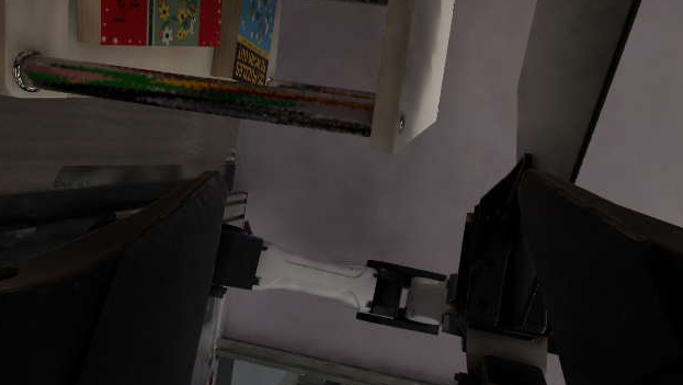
Operator: which is nearer, the black clipboard seen at 568,85 or point 205,364
Robot: the black clipboard seen at 568,85
Operator: When you look at this photo, can you tell me which of the two, point 33,180 or point 56,381, is positioned farther away from the camera that took it?
Robot: point 33,180
Operator: Length of the straight line joining point 33,180 and the black clipboard seen at 568,85 in meters?
Robot: 0.496 m
Operator: What depth would a depth sensor at the camera report for point 579,294 in meters?
Robot: 0.109 m
Operator: How far is point 111,257 to point 579,294 in meters?
Robot: 0.098 m
Operator: What is the true 3D distance from point 205,364 to point 136,54 in meters?
Robot: 0.627 m
